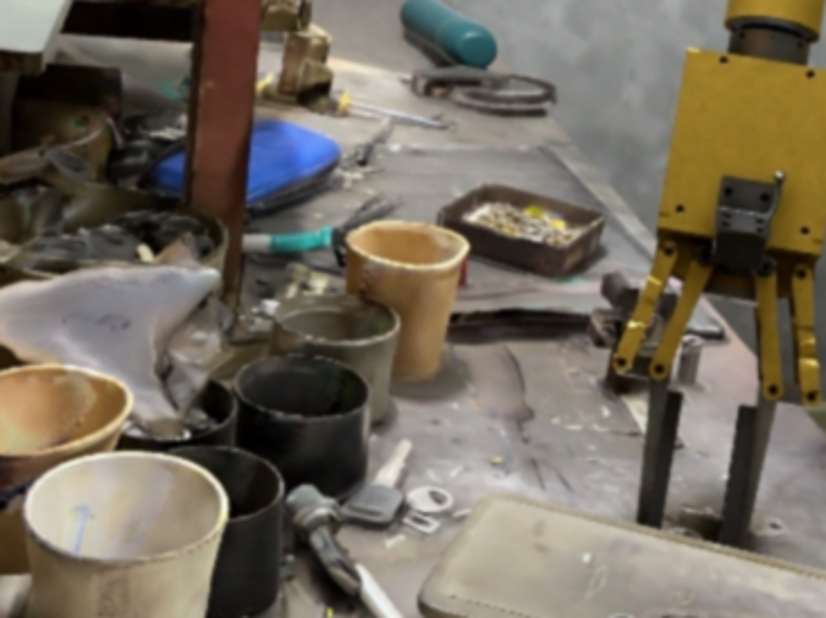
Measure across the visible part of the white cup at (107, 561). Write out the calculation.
True size ≈ 6.5 cm
Edge pixels: (29, 561), (214, 561)
Apparent size = 214 − 29 = 185 px
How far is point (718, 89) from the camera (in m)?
0.721
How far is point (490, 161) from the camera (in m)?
1.262
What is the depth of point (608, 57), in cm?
215.7
